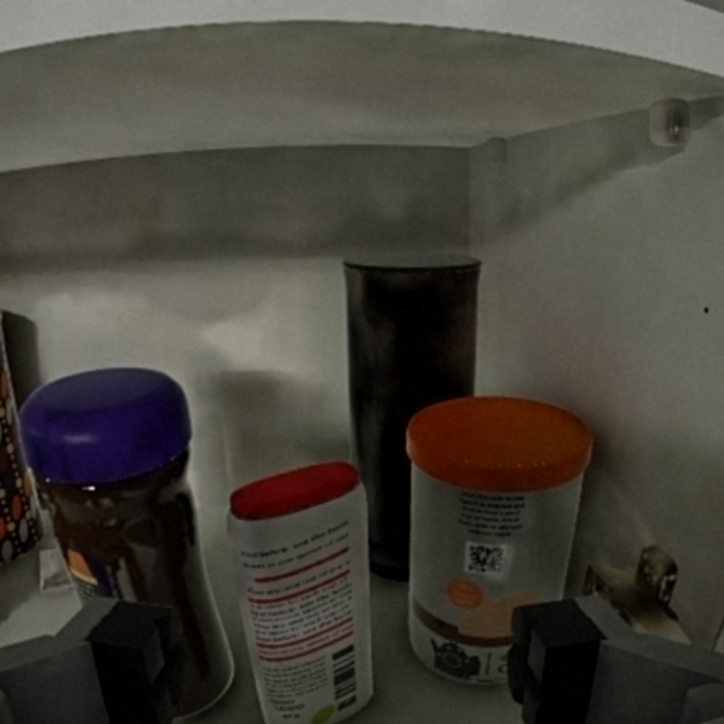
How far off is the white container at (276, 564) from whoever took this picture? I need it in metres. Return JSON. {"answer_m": 0.17}
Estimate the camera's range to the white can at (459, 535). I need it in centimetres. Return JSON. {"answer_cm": 20}
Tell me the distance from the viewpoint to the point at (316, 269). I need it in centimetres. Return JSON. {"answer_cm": 35}
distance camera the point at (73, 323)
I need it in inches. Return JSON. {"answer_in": 13}
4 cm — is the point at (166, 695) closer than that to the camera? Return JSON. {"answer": false}
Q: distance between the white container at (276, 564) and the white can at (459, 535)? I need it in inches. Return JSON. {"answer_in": 3}
